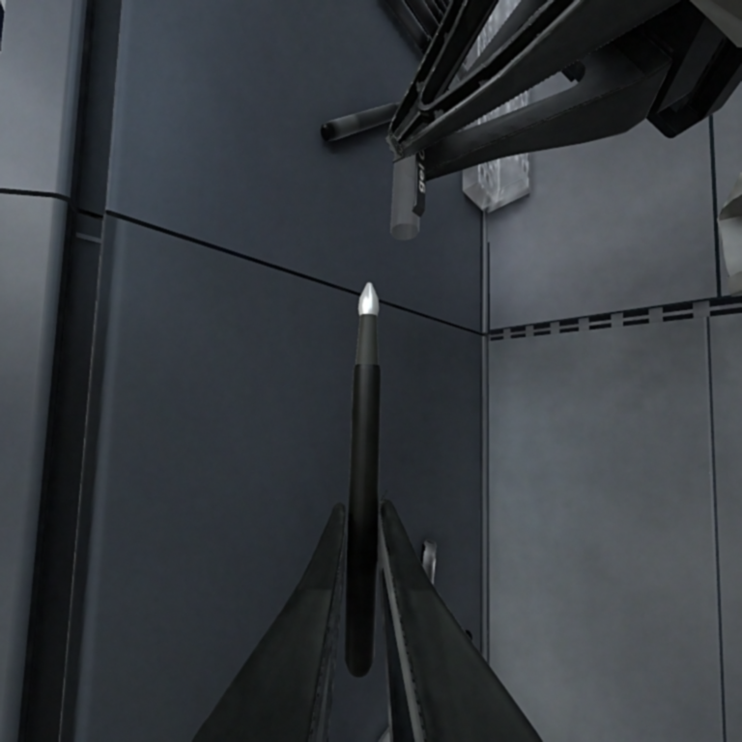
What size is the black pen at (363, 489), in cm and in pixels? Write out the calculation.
True size ~ 13.1 cm
Edge pixels: (358, 677), (369, 283)
Size in the image = sqrt((369 - 358)**2 + (677 - 283)**2) = 394 px
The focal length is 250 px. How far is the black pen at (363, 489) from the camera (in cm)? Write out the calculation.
Depth = focal length * true size / size in the image = 250 * 13.1 / 394 = 8.3 cm
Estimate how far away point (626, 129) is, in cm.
8.7
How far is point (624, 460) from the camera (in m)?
0.23
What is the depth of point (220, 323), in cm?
13.0
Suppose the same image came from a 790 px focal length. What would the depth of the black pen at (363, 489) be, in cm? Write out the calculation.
Depth = focal length * true size / size in the image = 790 * 13.1 / 394 = 26.3 cm
